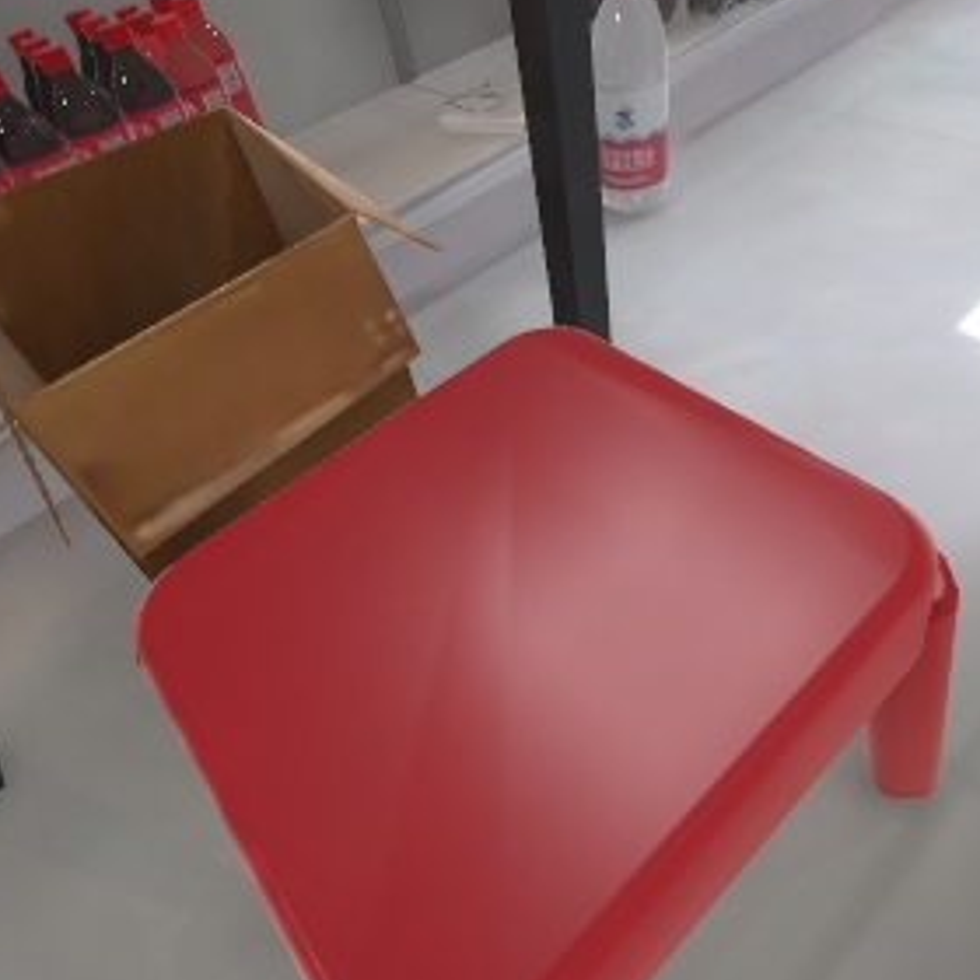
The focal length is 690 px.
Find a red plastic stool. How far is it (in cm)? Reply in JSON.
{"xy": [491, 705], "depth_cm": 25.2}
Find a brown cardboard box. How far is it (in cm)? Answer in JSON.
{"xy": [152, 348], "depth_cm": 42.2}
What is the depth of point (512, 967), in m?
0.199
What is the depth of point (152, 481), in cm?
41.9
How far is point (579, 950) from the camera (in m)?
0.202
